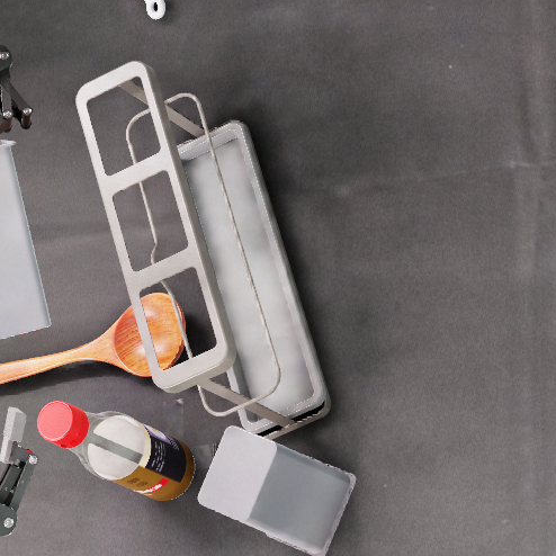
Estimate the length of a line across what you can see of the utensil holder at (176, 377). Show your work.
Actual span: about 25.2 cm
Edge pixels: (142, 62), (247, 409)
Span in pixels = sqrt((247 - 142)^2 + (409 - 62)^2) = 363 px
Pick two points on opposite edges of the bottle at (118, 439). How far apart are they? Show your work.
Actual span: about 4.8 cm
Edge pixels: (100, 478), (130, 416)
Span in pixels = sqrt((130 - 100)^2 + (478 - 416)^2) = 69 px
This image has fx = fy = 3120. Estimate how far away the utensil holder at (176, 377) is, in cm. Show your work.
Depth = focal length * actual span / span in pixels = 3120 * 25.2 / 363 = 216.6 cm
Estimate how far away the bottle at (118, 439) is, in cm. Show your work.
Depth = focal length * actual span / span in pixels = 3120 * 4.8 / 69 = 217.0 cm
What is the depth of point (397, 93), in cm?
226.7
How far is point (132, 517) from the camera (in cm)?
226.9
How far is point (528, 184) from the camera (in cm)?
220.1
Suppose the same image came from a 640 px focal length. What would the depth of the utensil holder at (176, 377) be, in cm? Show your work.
Depth = focal length * actual span / span in pixels = 640 * 25.2 / 363 = 44.4 cm
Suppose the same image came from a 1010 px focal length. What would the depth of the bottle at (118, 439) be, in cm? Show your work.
Depth = focal length * actual span / span in pixels = 1010 * 4.8 / 69 = 70.3 cm
